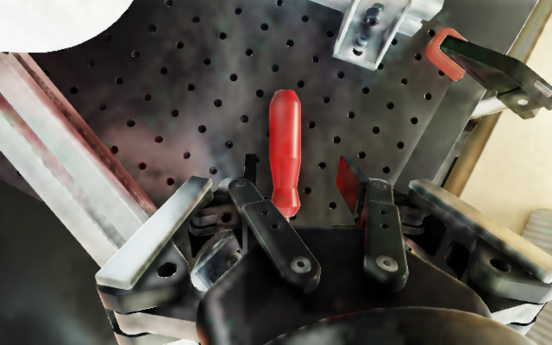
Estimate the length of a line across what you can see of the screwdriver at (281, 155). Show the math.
Actual span ~ 2.4 cm
Edges: (270, 155), (301, 155)
Span in the image = 301 - 270 = 31 px
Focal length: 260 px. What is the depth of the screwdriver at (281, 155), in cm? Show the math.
Depth = focal length * actual span / span in the image = 260 * 2.4 / 31 = 20.1 cm
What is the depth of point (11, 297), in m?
0.214
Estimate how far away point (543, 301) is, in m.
0.080
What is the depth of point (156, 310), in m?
0.074
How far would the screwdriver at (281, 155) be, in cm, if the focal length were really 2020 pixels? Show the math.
Depth = focal length * actual span / span in the image = 2020 * 2.4 / 31 = 156.4 cm
